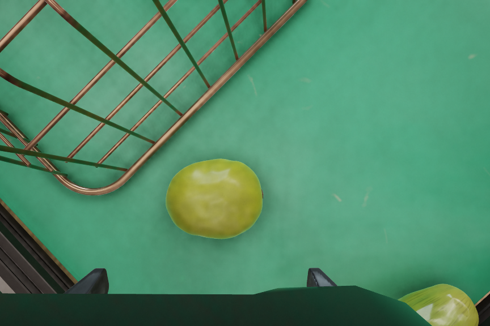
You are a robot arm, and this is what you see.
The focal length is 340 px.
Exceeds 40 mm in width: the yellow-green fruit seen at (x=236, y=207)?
Yes
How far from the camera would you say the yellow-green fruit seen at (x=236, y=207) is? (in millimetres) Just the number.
174
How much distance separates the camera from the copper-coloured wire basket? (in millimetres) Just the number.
96
